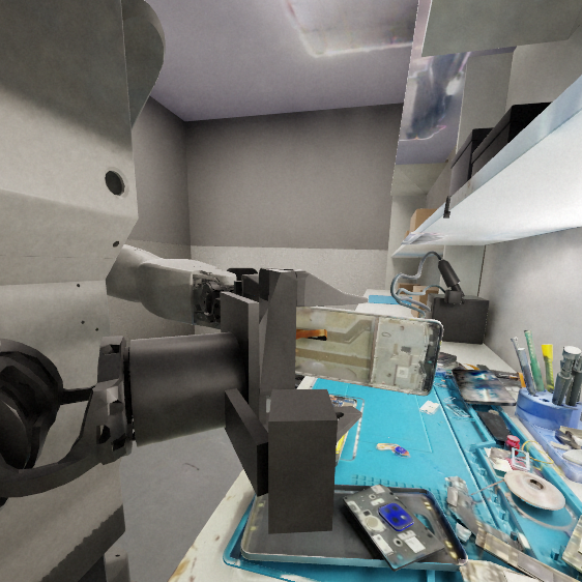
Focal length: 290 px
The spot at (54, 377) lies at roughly 15.8 centimetres from the camera.
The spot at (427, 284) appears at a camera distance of 199.6 centimetres.
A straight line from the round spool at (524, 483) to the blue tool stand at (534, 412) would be 16.7 centimetres long.
